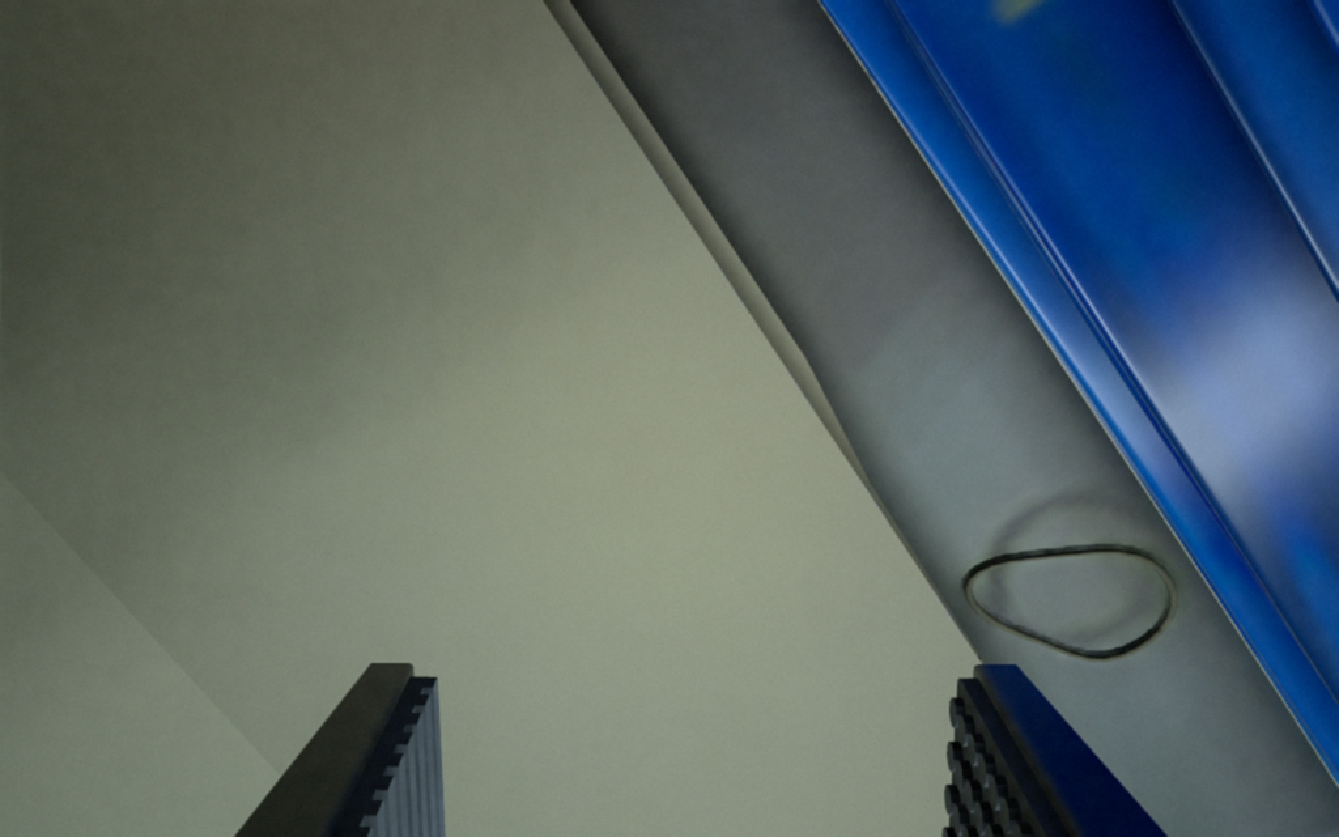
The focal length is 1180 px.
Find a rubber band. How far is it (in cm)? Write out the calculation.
Pixel: (1172, 610)
Opposite edges: (970, 606), (1178, 606)
Size in the image = 1178 - 970 = 208 px
Real size ≈ 4.4 cm
Distance from the camera = focal length · real size / size in the image = 1180 · 4.4 / 208 = 25.0 cm
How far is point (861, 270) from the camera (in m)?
0.228
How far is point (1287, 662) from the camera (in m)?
0.234
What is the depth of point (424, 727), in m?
0.122
